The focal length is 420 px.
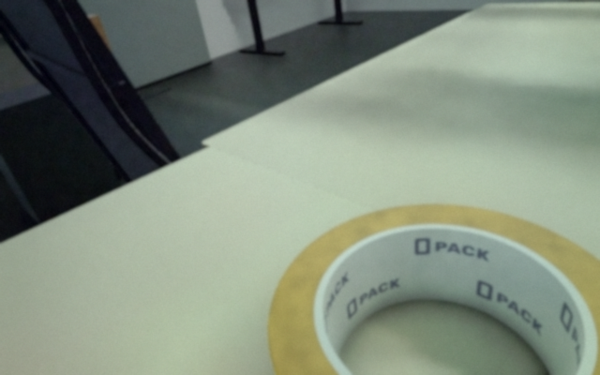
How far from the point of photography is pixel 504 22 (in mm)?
585

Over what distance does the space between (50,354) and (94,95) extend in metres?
0.492

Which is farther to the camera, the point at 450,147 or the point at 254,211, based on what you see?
the point at 450,147

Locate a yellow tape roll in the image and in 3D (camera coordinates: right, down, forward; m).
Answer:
(352, 272), at (0.020, 0.033, 0.163)

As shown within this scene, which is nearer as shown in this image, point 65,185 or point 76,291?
point 76,291

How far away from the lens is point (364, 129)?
0.348 m

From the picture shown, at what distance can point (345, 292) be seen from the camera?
0.535ft

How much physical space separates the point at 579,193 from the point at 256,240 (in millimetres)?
184

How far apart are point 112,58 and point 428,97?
0.353 metres

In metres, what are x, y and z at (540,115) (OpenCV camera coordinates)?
(0.186, -0.056, 0.322)

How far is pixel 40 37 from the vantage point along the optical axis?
597 mm

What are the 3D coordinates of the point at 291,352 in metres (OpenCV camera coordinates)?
(-0.003, 0.049, 0.125)

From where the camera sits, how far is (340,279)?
15.8 cm

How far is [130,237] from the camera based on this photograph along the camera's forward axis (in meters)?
0.262

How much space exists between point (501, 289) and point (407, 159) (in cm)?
14.5

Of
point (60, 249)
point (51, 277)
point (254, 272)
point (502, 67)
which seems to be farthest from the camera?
point (502, 67)

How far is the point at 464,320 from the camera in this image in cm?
17.3

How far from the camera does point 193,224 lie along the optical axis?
264 mm
